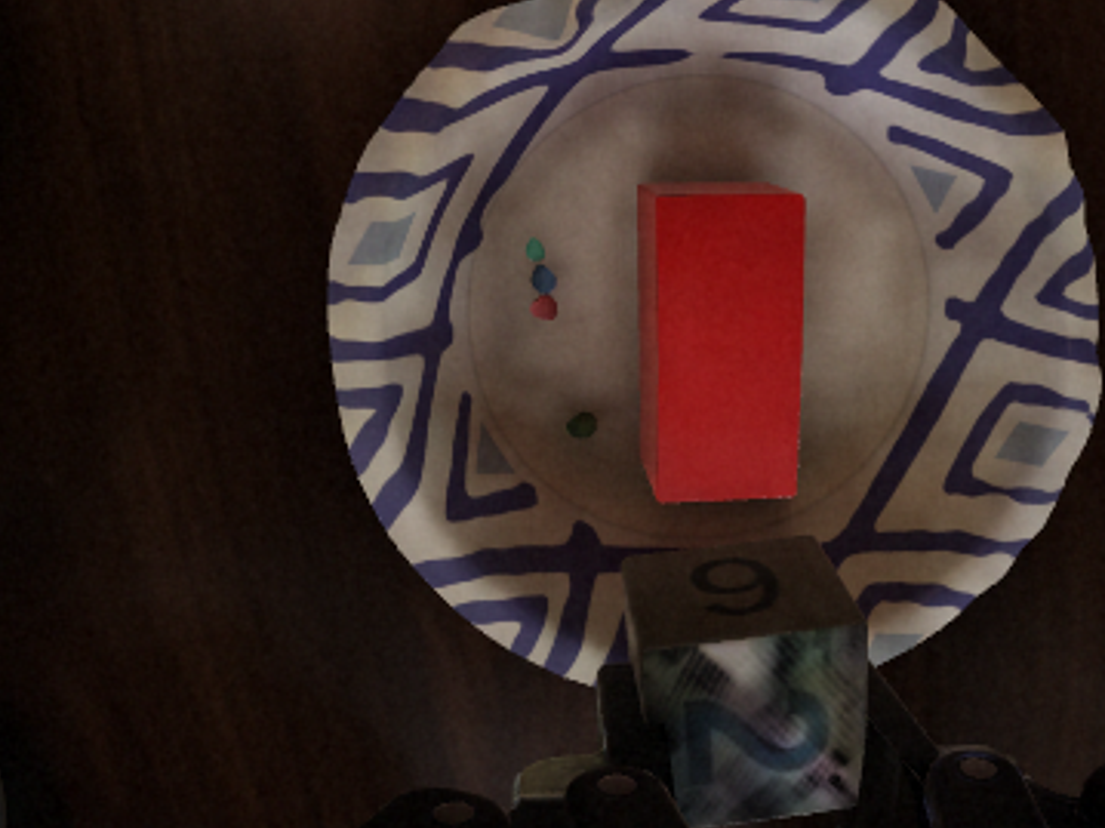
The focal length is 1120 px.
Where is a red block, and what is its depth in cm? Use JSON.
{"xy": [691, 250], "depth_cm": 19.7}
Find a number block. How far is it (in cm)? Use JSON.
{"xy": [786, 731], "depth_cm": 14.3}
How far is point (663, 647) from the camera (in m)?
0.14
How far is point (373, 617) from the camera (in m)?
0.26
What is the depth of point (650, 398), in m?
0.22
